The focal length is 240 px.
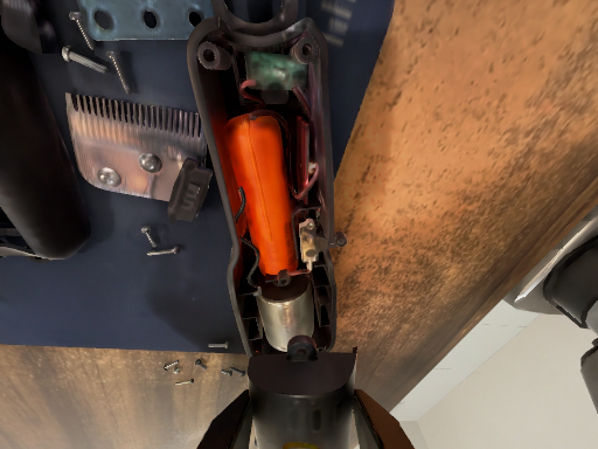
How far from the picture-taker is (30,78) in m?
0.08

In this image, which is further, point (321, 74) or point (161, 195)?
point (161, 195)

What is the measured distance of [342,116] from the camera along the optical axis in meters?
0.10

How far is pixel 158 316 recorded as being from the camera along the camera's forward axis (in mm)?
148

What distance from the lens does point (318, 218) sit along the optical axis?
0.10 m

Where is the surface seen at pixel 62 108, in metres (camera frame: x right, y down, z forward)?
(-0.084, -0.041, 0.086)

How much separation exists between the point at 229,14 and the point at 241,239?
67 mm

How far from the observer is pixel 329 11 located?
0.08 m

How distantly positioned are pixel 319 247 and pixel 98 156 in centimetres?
9.3

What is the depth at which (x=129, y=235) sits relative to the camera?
11.6cm

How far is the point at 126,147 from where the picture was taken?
9.2 cm

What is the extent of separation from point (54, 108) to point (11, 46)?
0.059ft

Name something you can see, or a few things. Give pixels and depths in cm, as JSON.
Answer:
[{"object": "orange battery", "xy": [254, 158], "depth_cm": 7.6}, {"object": "silver toothed blade", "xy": [101, 149], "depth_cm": 9.2}, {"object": "black ridged block", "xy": [197, 185], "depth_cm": 9.7}]

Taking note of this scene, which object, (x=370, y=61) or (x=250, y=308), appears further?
(x=250, y=308)

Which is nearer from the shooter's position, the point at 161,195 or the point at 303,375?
the point at 303,375

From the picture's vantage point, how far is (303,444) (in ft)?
0.24

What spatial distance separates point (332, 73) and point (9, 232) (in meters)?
0.15

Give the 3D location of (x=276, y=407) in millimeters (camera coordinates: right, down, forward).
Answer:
(-7, 53, 70)
